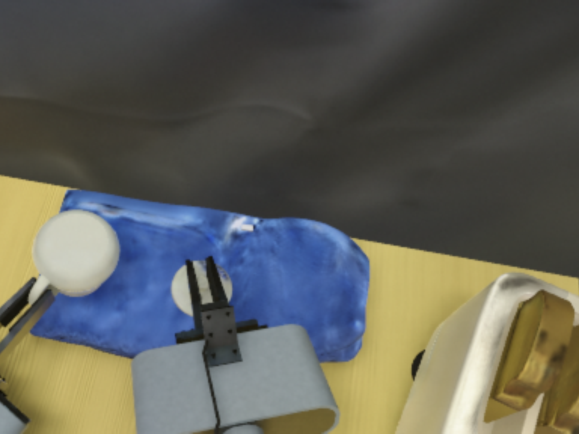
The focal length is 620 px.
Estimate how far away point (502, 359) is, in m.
0.536
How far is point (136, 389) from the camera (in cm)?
50.5
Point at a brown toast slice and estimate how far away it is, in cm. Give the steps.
Pixel: (548, 333)
Opposite edges: (516, 412), (552, 293)
Apparent span = √((552 - 516)² + (412 - 293)²) = 124 px
Real span ≈ 10.2 cm
Distance from the camera = focal length · real span / apparent span = 620 · 10.2 / 124 = 51.0 cm
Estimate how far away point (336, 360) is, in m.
0.682
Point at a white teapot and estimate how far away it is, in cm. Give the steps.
Pixel: (64, 258)
Opposite edges: (33, 260), (119, 245)
Apparent span = √((119 - 33)² + (260 - 245)²) = 87 px
Real span ≈ 8.3 cm
Distance from the camera = focal length · real span / apparent span = 620 · 8.3 / 87 = 59.1 cm
